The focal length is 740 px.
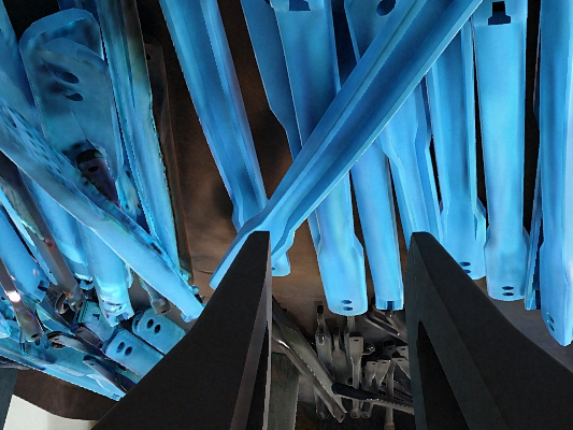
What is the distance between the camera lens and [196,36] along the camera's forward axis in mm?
130

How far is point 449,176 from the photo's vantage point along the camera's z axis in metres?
0.168

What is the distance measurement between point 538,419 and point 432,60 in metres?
0.055

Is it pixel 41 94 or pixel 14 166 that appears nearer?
pixel 41 94

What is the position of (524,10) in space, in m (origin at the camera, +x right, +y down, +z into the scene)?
(0.035, -0.030, 0.108)

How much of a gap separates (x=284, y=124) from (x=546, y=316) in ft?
0.341

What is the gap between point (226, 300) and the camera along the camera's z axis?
9.7cm

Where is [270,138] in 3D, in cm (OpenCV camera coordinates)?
(-0.4, -1.7, 16.6)

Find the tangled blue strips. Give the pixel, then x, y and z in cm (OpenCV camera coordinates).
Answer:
(122, 100), at (-2.9, -2.0, 13.1)

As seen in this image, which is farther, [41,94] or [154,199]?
[154,199]

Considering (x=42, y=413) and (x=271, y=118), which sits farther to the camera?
(x=42, y=413)

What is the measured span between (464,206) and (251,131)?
5.6 centimetres

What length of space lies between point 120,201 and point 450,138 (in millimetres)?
76

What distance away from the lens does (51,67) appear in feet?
0.367

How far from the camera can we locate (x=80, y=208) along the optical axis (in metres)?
0.125

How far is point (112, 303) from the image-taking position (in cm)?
21.8

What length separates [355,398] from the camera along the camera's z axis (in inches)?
12.38

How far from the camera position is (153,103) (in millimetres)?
147
